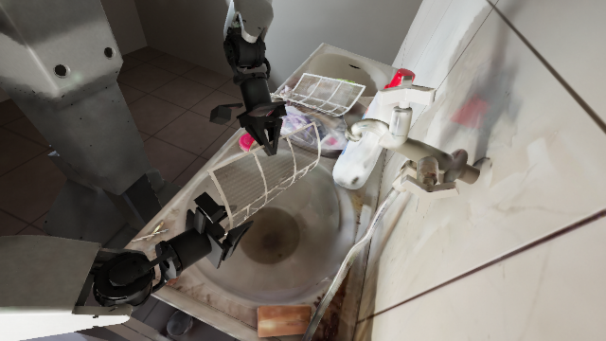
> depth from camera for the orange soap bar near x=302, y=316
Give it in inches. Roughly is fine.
17 inches.
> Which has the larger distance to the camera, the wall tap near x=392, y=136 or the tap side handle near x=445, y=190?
Farther: the wall tap
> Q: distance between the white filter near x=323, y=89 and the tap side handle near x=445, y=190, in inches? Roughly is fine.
They're about 30 inches apart.
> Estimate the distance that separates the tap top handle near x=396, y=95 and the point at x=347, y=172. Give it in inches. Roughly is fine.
Looks like 17 inches.
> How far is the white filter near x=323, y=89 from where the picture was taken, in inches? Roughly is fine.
It's about 36 inches away.
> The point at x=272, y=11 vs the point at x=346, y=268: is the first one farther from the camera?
yes
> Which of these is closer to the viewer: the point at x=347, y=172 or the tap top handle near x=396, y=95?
Should be the tap top handle near x=396, y=95.
